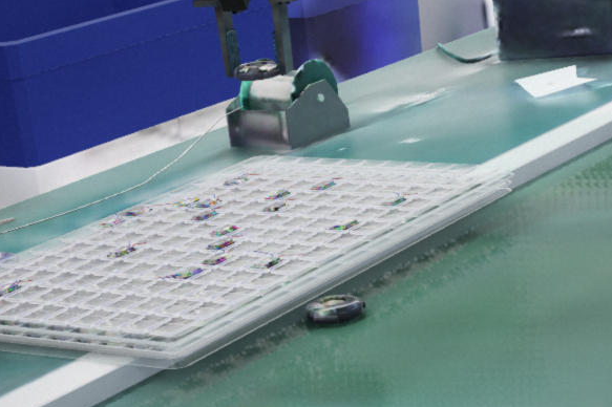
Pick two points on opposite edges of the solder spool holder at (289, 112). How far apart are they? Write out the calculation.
Physical size ~ 12.2 cm
Edges: (227, 127), (337, 93)
Size in the image = sqrt((337 - 227)**2 + (127 - 93)**2) = 115 px
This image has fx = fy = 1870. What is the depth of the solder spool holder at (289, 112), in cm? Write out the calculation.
Depth = focal length * physical size / size in the image = 1870 * 12.2 / 115 = 198.4 cm
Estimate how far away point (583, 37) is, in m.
2.283
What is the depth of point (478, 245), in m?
1.603
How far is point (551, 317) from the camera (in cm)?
139.9
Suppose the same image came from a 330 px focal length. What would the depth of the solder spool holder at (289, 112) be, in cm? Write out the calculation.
Depth = focal length * physical size / size in the image = 330 * 12.2 / 115 = 35.0 cm
